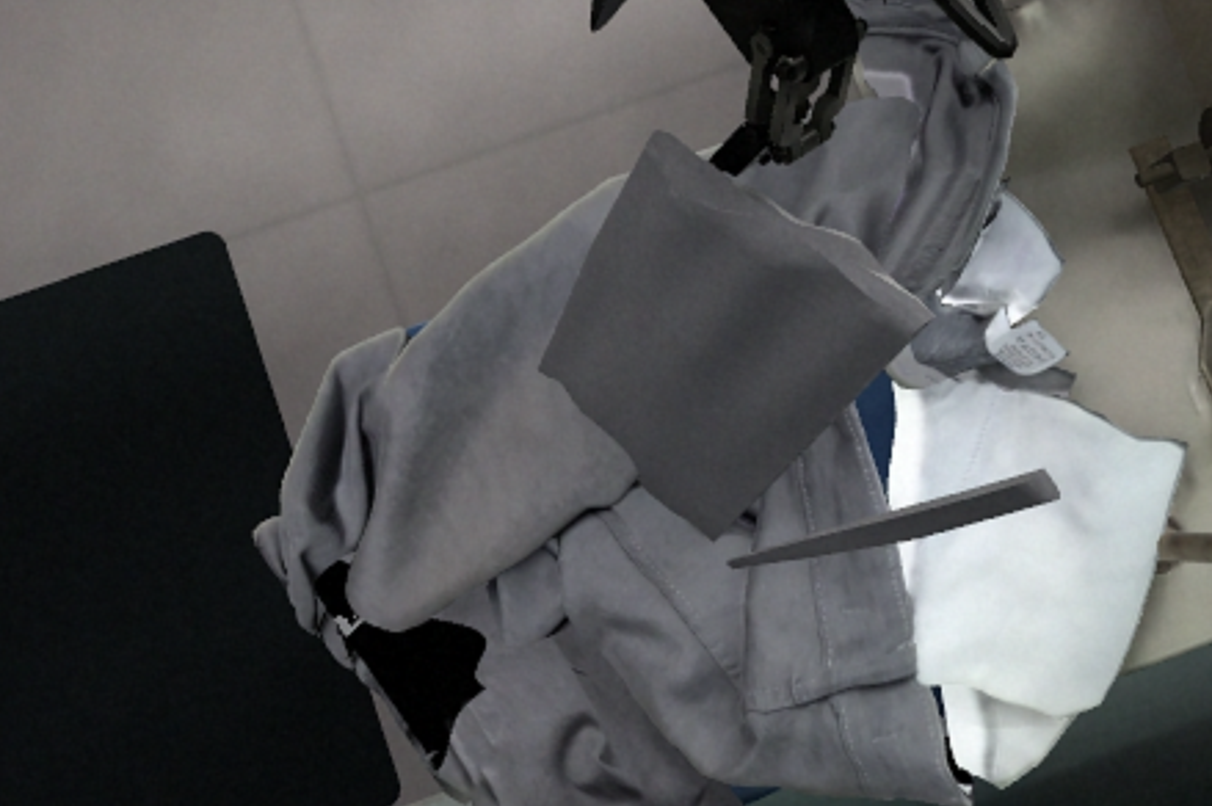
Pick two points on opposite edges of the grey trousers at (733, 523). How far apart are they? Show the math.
Actual size ≈ 40.1 cm
Endpoints: (422, 762), (1062, 272)
Size in pixels = √((1062 - 422)² + (762 - 272)²) = 806 px
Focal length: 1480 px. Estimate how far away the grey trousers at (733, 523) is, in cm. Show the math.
Distance from the camera = focal length × actual size / size in pixels = 1480 × 40.1 / 806 = 73.6 cm
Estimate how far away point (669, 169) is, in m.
0.582
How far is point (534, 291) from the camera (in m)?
0.750
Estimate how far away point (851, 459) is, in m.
0.724
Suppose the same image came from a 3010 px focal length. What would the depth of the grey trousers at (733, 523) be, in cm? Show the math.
Distance from the camera = focal length × actual size / size in pixels = 3010 × 40.1 / 806 = 149.8 cm
